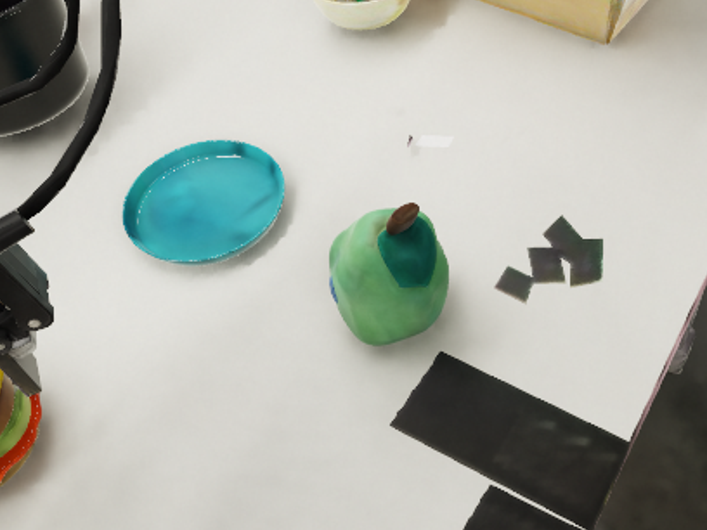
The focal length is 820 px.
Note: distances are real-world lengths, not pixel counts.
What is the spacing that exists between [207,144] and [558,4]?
25.5 centimetres

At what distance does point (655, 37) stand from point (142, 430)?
42.3 cm

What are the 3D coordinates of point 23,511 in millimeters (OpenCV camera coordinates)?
(-158, 119, 412)

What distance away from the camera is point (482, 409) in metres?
0.408

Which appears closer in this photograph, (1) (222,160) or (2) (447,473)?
(2) (447,473)

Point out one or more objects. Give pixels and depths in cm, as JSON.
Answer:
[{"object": "teal plate", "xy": [208, 179], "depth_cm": 53.2}, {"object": "green pear", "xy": [380, 264], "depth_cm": 38.5}, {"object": "white bowl", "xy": [371, 14], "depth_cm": 57.7}]

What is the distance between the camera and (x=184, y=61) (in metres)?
0.613

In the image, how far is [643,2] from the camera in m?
0.576

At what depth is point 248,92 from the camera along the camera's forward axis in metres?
0.582

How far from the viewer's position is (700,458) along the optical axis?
1148mm

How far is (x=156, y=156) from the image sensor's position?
55.4cm

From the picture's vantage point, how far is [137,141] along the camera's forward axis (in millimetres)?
566

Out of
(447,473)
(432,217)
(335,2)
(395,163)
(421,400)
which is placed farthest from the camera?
(335,2)

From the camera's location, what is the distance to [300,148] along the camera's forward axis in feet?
1.776

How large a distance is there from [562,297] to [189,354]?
20.5cm

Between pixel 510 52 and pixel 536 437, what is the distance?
29.5cm

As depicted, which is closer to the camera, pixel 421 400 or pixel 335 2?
pixel 421 400

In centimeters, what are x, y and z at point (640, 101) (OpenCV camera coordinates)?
(18.8, -10.8, 52.7)
